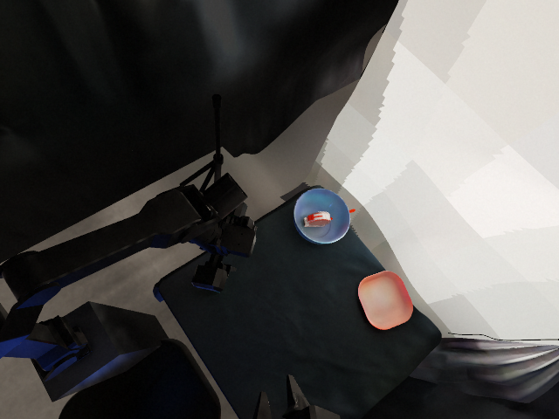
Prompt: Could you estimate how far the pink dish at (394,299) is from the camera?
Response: around 81.4 cm

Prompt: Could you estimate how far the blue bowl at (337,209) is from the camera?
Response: around 84.3 cm

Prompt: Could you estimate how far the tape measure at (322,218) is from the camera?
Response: around 78.9 cm

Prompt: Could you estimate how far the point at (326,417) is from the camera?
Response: around 40.4 cm

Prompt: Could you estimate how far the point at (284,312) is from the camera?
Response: around 76.0 cm

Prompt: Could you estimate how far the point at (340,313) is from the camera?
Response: around 78.1 cm

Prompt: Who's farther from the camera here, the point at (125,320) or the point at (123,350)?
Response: the point at (125,320)

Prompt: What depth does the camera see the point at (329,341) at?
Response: around 75.2 cm

